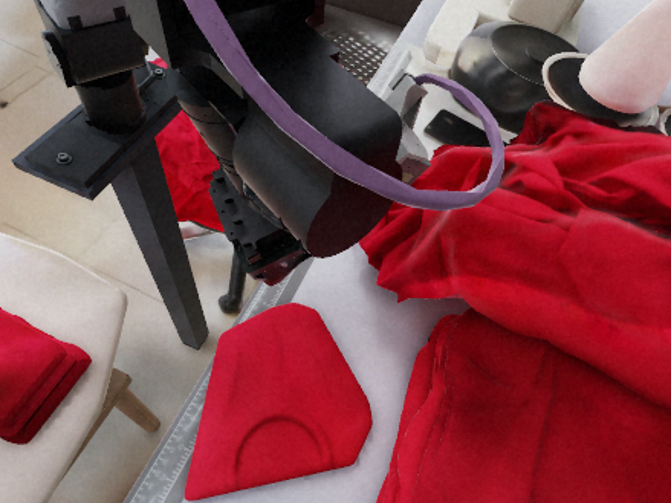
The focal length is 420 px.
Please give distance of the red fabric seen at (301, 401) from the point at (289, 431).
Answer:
~2.9 centimeters
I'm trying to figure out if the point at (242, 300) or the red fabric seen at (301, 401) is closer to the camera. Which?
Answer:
the red fabric seen at (301, 401)
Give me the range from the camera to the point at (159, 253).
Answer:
~73.0 centimeters
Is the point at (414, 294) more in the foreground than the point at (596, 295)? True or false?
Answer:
false
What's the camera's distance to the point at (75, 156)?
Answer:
~47.3 centimeters
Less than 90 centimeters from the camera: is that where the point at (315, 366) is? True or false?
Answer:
true
